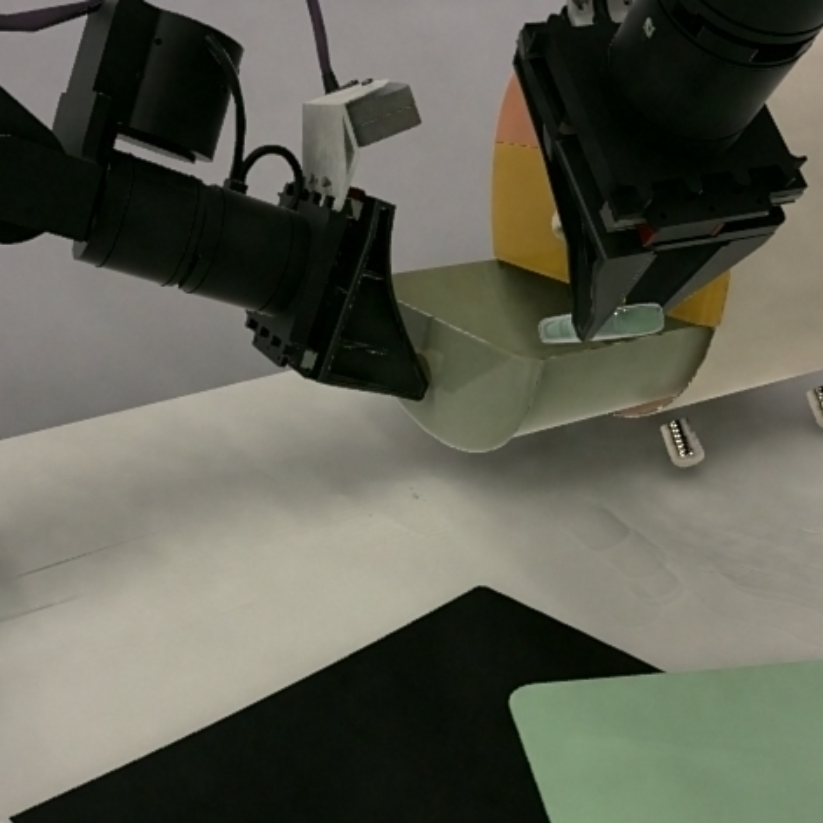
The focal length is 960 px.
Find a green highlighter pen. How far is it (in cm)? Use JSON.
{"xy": [636, 317], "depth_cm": 40.3}
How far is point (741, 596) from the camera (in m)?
0.457
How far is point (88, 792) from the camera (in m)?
0.339
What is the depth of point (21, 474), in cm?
63.9
